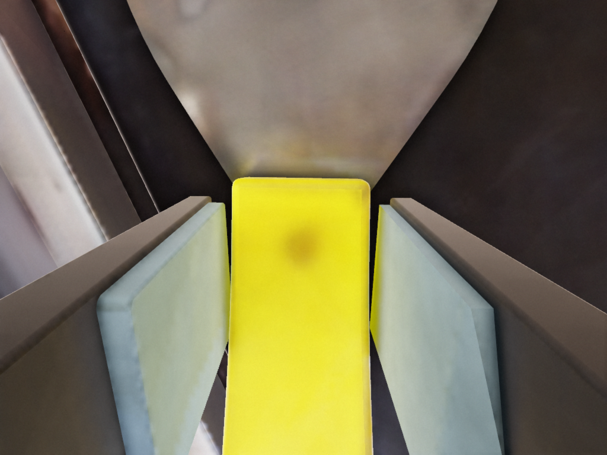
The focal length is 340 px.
[INFO] the spot at pixel (139, 70) depth value: 79 mm
[INFO] the spot at pixel (144, 187) depth value: 128 mm
[INFO] the spot at pixel (266, 157) depth value: 66 mm
[INFO] the spot at pixel (105, 157) depth value: 124 mm
[INFO] the spot at pixel (333, 400) depth value: 66 mm
[INFO] the spot at pixel (316, 151) depth value: 65 mm
[INFO] distance the spot at pixel (139, 70) to the spot at pixel (144, 187): 57 mm
